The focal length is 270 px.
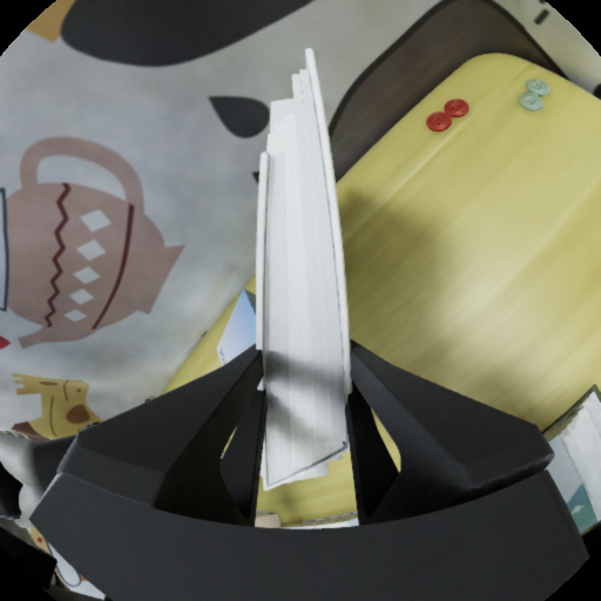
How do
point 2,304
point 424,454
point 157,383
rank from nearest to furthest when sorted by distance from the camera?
point 424,454 < point 2,304 < point 157,383

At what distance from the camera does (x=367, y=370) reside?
0.210ft

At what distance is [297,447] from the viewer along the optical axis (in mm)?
98

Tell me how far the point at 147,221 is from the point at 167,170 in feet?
0.17

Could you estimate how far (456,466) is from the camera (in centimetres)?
2.5

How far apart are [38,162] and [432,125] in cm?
35.4

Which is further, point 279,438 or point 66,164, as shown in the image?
point 66,164

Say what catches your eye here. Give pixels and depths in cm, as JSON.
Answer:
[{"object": "pale green buttons", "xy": [528, 105], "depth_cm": 13.9}, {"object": "white album", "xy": [291, 169], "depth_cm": 6.6}, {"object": "red button", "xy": [456, 110], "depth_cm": 19.5}, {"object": "red buttons", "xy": [439, 119], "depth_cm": 20.8}]

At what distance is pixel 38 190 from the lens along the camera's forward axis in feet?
0.40

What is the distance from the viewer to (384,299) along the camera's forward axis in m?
0.23

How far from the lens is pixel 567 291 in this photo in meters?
0.12

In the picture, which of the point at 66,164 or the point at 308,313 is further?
the point at 66,164

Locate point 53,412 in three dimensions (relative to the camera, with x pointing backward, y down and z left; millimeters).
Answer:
(-312, 209, 460)

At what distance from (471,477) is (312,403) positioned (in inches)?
2.81

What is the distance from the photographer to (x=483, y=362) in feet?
0.54

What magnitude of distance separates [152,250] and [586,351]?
0.39 metres

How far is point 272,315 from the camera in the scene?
8.0 centimetres

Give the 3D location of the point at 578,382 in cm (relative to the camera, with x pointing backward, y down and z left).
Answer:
(-10.9, 5.8, -19.8)
